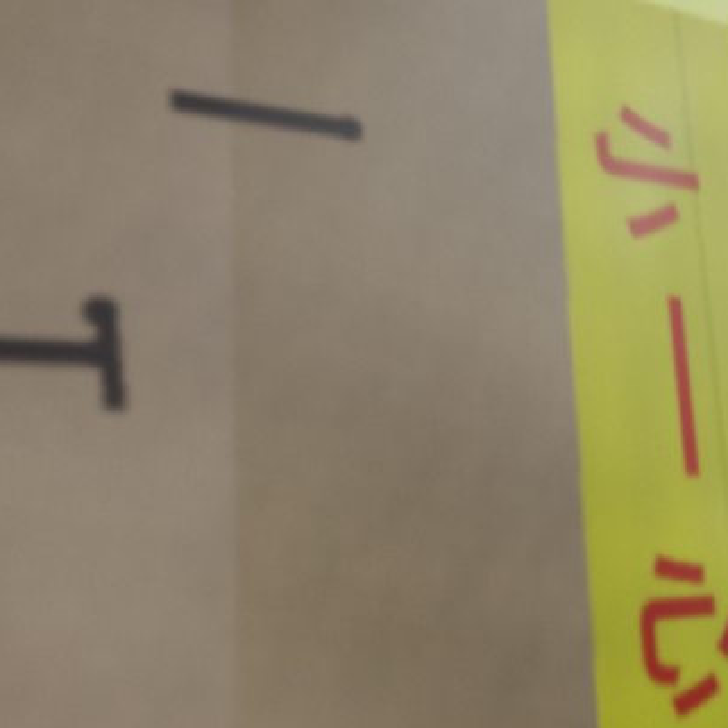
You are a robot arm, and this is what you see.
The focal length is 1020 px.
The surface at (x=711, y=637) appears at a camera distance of 6 cm.
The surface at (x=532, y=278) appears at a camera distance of 6 cm.
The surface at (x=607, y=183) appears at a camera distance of 7 cm.
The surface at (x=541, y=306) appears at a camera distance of 6 cm.
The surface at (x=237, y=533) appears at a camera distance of 5 cm.
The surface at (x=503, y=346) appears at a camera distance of 6 cm.
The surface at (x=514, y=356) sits 6 cm from the camera.
